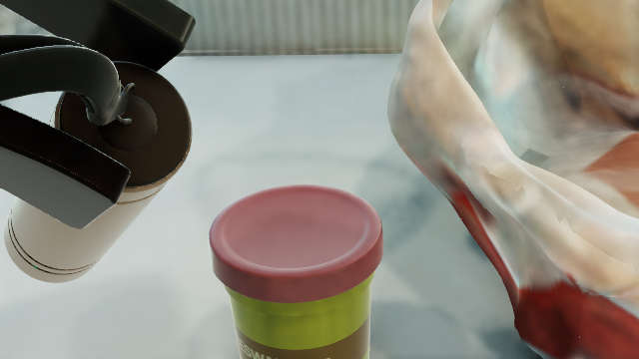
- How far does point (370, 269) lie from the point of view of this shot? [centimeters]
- Around 29.7 centimetres
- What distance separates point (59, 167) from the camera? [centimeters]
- Around 17.5 centimetres
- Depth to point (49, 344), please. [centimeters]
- Around 35.6 centimetres
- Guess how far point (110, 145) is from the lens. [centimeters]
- Around 19.5 centimetres
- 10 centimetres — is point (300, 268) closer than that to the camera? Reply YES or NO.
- NO
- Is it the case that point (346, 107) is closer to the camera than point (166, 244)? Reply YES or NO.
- NO
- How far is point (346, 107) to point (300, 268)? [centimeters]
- Around 21.6 centimetres
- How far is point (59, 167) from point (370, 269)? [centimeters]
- Around 13.7 centimetres
